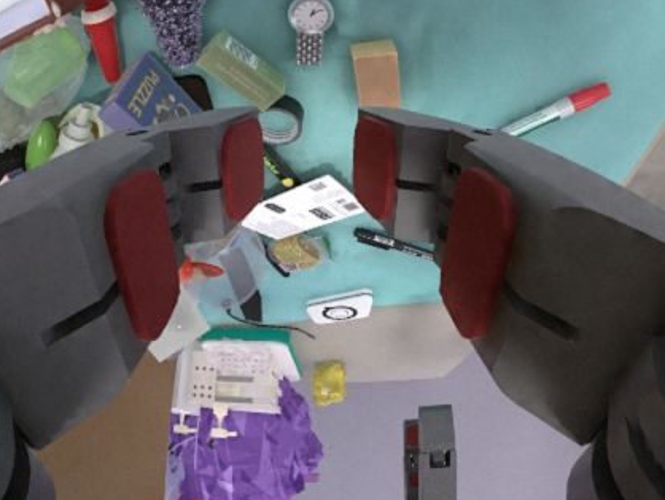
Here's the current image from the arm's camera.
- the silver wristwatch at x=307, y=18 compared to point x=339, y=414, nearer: the silver wristwatch at x=307, y=18
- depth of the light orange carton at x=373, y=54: 20.5 cm
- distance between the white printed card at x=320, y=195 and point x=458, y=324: 25.3 cm
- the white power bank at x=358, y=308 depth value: 53.9 cm
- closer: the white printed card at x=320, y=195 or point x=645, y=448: point x=645, y=448
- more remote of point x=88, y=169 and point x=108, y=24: point x=108, y=24
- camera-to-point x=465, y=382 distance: 171.6 cm
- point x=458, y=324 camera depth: 7.0 cm
